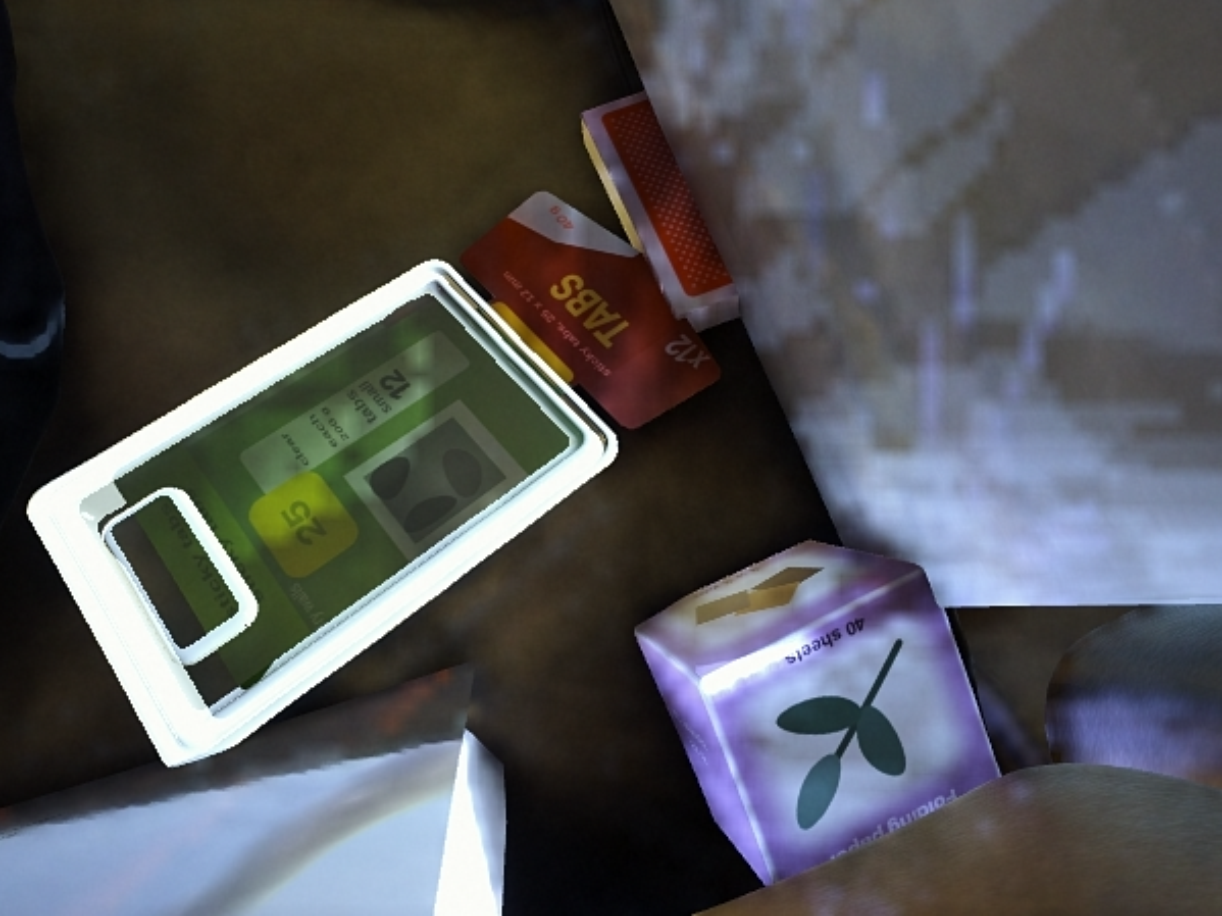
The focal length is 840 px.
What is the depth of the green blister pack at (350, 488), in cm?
23.9
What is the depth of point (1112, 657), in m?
0.199
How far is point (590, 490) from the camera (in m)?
0.257
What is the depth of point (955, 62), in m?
0.109
